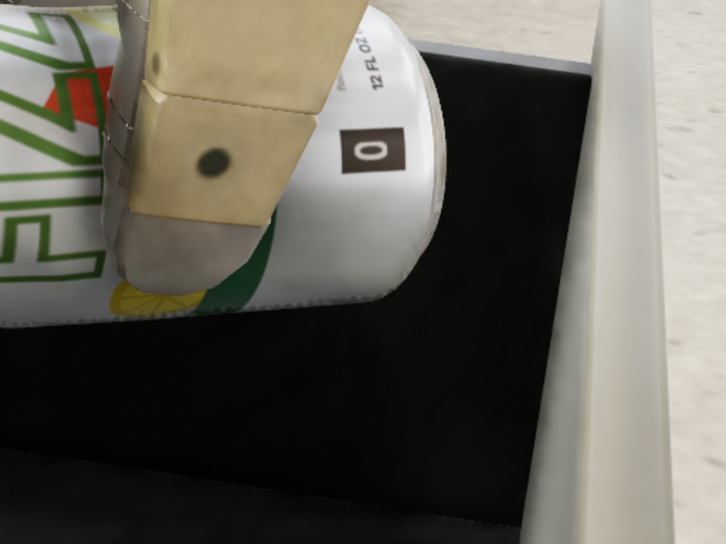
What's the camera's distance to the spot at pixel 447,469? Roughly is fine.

57 centimetres.

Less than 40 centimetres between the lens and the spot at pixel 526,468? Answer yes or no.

No.

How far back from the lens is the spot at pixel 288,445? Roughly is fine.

57 centimetres.

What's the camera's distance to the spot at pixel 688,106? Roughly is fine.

192 centimetres.

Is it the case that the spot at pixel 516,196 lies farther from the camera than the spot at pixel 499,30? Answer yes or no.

No.

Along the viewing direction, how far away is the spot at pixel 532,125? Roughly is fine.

53 centimetres.

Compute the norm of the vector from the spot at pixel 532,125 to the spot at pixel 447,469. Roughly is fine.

10 centimetres.

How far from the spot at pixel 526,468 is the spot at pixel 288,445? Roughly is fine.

7 centimetres.

